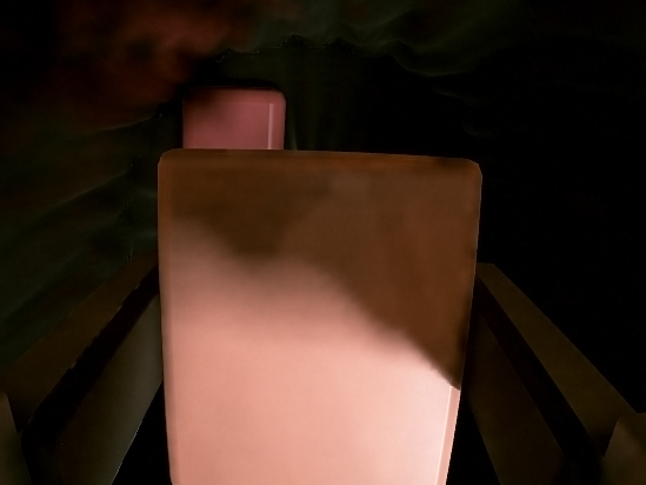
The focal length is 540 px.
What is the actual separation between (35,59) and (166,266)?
8.9 centimetres

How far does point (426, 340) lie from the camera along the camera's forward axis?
6.6 centimetres

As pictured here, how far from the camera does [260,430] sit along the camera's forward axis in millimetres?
68

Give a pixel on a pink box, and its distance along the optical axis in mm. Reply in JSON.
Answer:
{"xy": [291, 324], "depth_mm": 66}

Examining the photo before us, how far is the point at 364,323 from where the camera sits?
0.216ft

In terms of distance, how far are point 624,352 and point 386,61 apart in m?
0.158

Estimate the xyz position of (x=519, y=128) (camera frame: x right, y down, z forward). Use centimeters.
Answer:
(6.9, -4.0, 17.9)

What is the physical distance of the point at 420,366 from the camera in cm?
6.7

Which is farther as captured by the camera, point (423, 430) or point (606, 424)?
point (423, 430)

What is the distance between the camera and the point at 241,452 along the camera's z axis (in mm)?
69

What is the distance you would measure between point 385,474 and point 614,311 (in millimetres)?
126

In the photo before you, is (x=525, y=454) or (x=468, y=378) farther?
(x=468, y=378)

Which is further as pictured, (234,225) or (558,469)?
(234,225)

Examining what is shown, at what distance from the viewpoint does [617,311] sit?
0.521 feet

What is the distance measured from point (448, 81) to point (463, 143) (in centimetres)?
3.9

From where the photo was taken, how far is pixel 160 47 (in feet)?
0.553

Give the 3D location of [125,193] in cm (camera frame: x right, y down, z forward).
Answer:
(-9.1, -2.3, 24.0)

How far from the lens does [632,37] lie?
0.093m
